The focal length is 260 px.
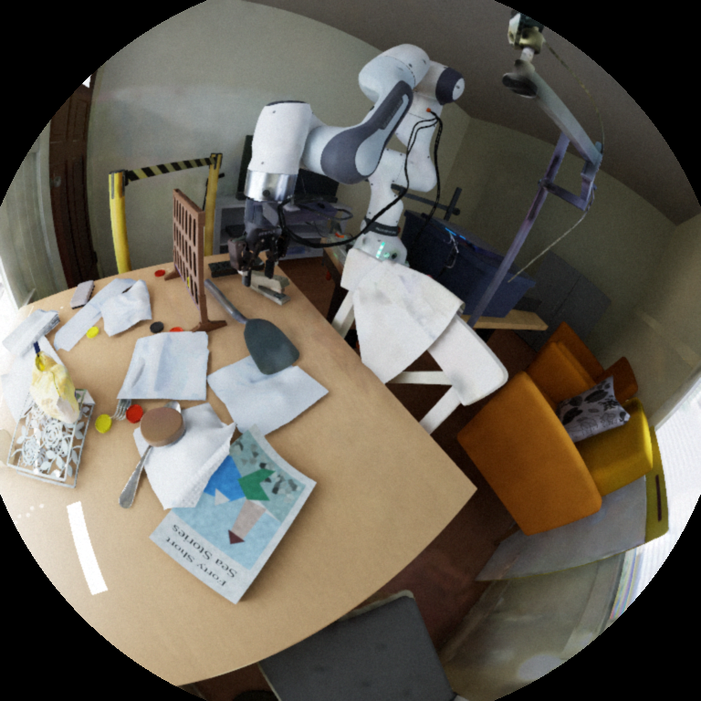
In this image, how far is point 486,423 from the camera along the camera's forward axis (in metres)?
0.938

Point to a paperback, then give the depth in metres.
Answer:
[206, 533], 0.218 metres

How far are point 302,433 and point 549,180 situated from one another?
86.2cm

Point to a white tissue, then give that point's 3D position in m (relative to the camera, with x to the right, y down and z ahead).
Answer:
(168,464), at (-0.235, 0.147, 0.257)

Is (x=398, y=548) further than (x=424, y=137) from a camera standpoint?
No

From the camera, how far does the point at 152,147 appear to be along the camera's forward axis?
3.616 ft

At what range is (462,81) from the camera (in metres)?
0.333

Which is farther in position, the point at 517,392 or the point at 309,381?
the point at 517,392

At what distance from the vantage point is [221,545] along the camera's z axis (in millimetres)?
216

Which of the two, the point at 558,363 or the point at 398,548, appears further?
the point at 558,363

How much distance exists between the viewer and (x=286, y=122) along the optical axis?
275 mm

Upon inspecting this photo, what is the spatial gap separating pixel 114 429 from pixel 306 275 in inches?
85.27

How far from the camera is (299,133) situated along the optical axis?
30.0cm

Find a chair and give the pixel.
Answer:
(452,347)

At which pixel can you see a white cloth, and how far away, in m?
(402, 332), 0.492 m

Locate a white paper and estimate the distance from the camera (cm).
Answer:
[273,405], 38.9 cm

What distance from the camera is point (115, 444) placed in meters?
0.263

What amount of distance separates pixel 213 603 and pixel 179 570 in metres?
0.057

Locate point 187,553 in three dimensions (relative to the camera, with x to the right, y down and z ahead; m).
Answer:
(-0.185, 0.231, 0.191)

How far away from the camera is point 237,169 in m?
1.684

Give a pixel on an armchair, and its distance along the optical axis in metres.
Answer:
(567, 484), 0.623 metres

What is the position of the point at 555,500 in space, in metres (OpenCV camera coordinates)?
(0.781, 0.572, 0.658)

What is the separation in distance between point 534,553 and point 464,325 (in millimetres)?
1067
